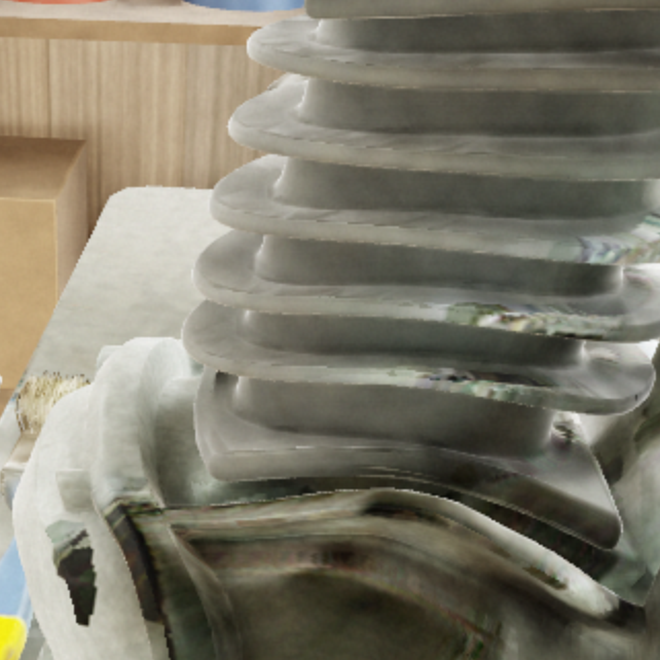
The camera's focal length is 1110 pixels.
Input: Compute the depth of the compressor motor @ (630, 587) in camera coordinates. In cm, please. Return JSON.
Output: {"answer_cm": 19.9}
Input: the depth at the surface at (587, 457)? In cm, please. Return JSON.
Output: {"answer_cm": 21.5}
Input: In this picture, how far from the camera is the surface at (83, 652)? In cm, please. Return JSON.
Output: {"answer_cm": 18.9}
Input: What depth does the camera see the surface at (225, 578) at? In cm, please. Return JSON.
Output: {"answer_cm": 18.5}
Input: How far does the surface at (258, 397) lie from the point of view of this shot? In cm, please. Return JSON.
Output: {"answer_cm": 21.4}
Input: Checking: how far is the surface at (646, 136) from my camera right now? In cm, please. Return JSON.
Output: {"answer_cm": 17.5}
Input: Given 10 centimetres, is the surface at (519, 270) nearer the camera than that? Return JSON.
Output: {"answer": false}
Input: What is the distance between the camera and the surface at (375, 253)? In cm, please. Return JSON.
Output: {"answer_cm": 18.8}
